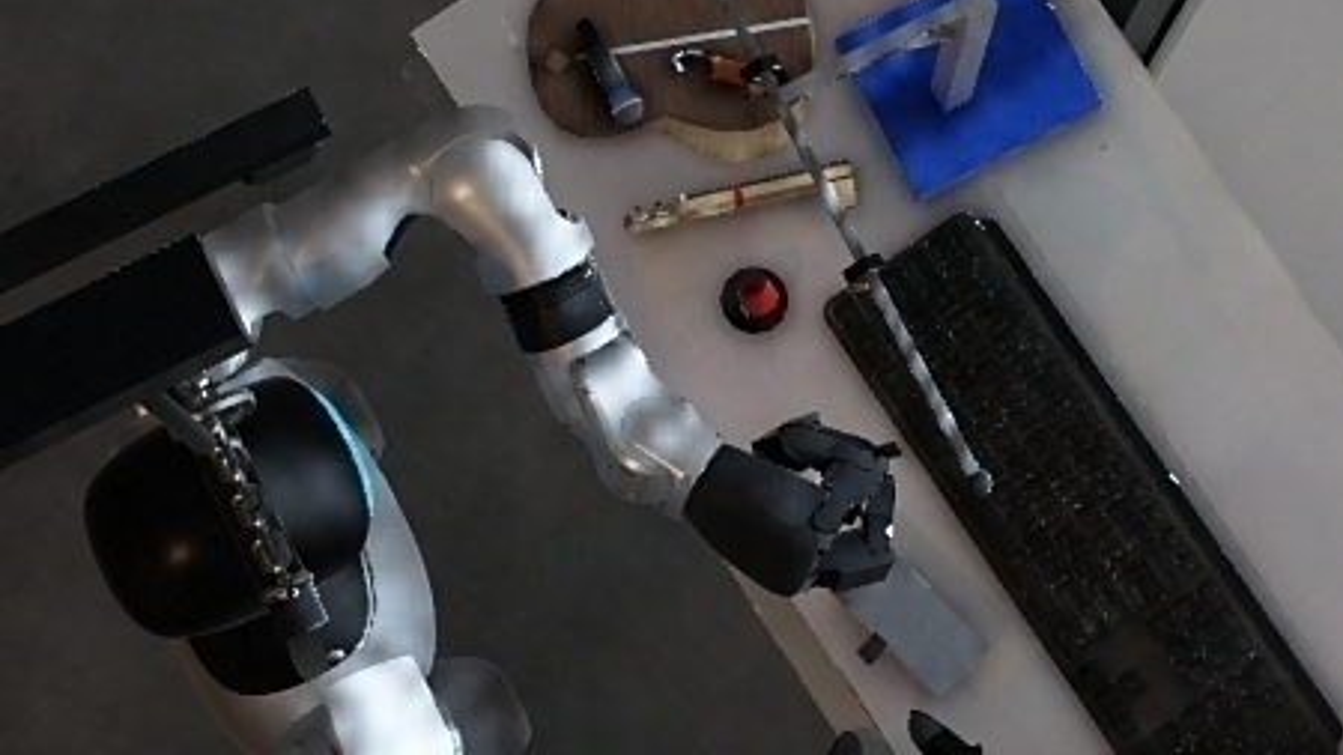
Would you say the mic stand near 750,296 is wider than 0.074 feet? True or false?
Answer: true
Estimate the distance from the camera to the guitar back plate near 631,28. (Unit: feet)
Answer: 8.1 feet
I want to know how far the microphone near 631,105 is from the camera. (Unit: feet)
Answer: 8.0 feet
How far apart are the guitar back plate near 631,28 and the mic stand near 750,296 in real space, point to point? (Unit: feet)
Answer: 0.7 feet
